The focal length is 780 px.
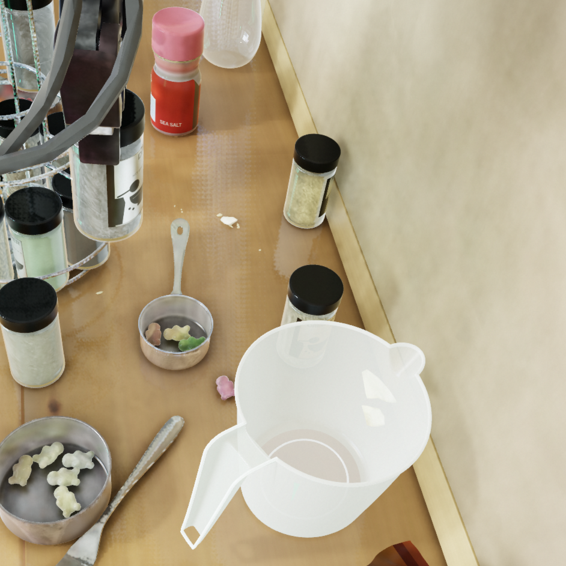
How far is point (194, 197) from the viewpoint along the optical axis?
80.5cm

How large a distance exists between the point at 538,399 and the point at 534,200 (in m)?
0.120

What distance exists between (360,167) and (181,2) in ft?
1.572

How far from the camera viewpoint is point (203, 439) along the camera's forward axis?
62.4 centimetres

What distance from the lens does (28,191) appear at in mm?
633

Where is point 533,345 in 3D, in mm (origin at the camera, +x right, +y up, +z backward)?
(151, -38, -470)

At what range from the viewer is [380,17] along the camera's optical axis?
2.190 ft

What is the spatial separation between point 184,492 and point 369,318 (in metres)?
0.230

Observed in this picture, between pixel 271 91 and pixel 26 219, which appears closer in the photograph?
pixel 26 219

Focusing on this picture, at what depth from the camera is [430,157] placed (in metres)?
0.588

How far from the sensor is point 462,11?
53.5cm

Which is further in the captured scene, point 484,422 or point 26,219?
point 26,219

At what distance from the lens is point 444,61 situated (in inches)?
22.11

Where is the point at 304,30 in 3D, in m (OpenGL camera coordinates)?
(0.024, 0.282, -0.863)

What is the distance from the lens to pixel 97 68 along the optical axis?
1.117ft

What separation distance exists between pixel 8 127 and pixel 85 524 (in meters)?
0.351

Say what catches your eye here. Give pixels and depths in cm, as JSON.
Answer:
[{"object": "clear glass", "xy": [230, 47], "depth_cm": 92.1}, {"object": "pale jelly sweet", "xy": [67, 461], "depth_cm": 58.3}, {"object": "clear measuring jug", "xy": [319, 388], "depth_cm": 61.4}]

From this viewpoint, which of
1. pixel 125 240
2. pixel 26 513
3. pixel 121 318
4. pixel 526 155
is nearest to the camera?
pixel 526 155
